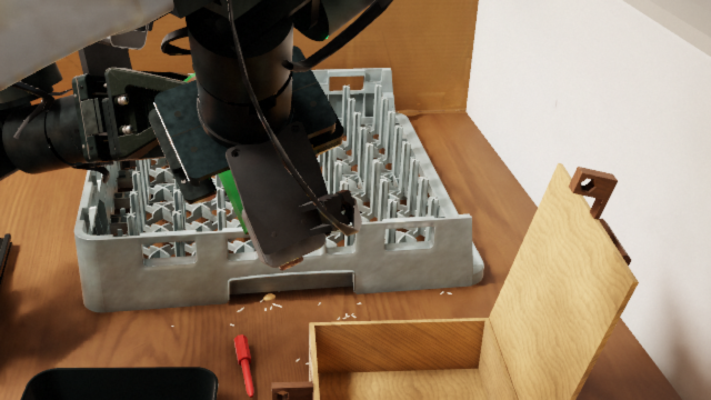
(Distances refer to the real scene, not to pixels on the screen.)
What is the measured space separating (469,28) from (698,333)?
2.448ft

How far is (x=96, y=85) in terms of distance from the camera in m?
0.628

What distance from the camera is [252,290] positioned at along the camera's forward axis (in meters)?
1.029

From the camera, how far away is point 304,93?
0.549 m

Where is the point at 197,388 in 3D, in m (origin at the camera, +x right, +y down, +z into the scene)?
(-0.161, 0.191, 0.857)

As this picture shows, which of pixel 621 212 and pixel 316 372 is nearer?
pixel 316 372

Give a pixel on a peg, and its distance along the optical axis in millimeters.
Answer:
[242,346], 924 millimeters

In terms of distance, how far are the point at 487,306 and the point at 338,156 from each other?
1.343ft

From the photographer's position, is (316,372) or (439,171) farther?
(439,171)

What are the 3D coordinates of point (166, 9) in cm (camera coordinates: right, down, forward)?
(-8.9, -8.9, 39.4)

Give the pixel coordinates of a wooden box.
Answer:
[544,353]

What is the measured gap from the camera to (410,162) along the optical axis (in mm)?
1155

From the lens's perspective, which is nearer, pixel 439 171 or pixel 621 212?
pixel 621 212

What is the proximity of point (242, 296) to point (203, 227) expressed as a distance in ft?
0.435

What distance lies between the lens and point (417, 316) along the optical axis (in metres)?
1.006

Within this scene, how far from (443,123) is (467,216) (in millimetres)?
494

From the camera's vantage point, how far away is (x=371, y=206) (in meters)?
1.169

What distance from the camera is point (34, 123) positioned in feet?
2.214

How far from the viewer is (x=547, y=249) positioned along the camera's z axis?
792mm
